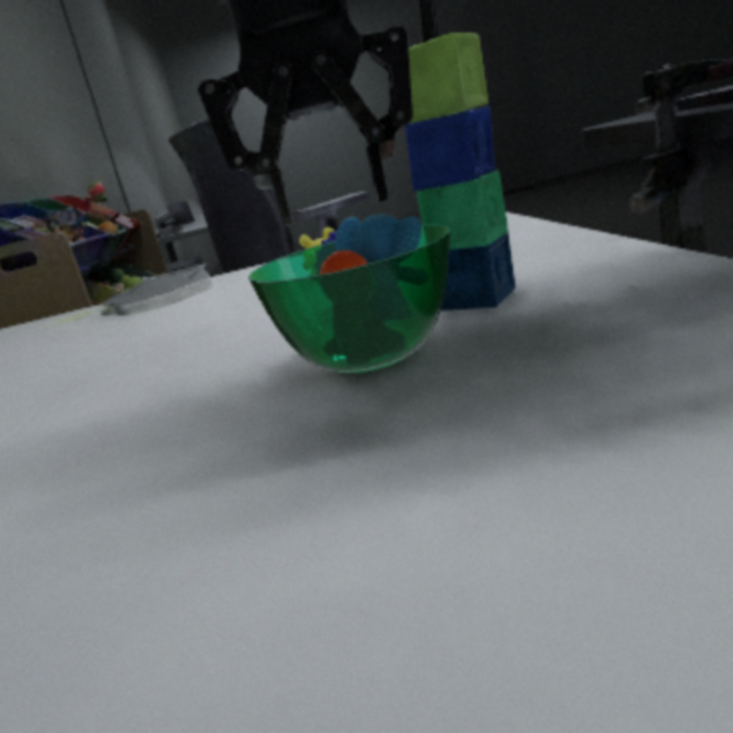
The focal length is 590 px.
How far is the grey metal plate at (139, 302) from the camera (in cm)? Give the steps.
Real span ≈ 19.0 cm
Edge pixels: (99, 311), (209, 274)
Span in the image = √((209 - 99)² + (311 - 274)²) = 116 px
Distance = focal length × real span / span in the image = 590 × 19.0 / 116 = 96.6 cm
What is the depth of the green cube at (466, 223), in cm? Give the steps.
Real span ≈ 5.3 cm
Edge pixels: (456, 183), (473, 246)
Span in the image = √((473 - 456)² + (246 - 183)²) = 65 px
Distance = focal length × real span / span in the image = 590 × 5.3 / 65 = 48.1 cm
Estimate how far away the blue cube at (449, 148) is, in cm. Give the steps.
Real span ≈ 7.2 cm
Edge pixels: (409, 155), (492, 141)
Span in the image = √((492 - 409)² + (155 - 141)²) = 84 px
Distance = focal length × real span / span in the image = 590 × 7.2 / 84 = 50.6 cm
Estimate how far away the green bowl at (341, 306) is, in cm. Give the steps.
Real span ≈ 12.2 cm
Edge pixels: (273, 320), (445, 288)
Span in the image = √((445 - 273)² + (320 - 288)²) = 175 px
Distance = focal length × real span / span in the image = 590 × 12.2 / 175 = 41.1 cm
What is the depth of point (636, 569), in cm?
19.7
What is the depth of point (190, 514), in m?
0.302
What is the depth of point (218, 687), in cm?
19.3
